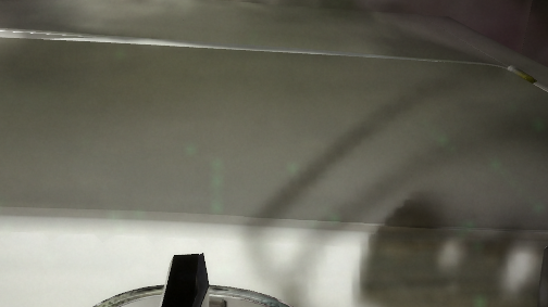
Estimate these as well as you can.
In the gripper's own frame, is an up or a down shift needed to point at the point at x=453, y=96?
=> down
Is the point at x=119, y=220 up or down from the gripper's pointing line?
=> down
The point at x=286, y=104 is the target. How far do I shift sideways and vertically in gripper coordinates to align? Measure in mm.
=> right: 8, down: 34
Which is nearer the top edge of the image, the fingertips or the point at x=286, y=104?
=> the point at x=286, y=104
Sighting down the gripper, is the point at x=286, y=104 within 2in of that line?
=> yes
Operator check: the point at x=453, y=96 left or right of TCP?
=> right
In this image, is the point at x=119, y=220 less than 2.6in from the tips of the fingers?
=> no
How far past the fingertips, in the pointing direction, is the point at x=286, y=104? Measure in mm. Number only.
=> 341
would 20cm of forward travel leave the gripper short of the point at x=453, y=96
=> yes
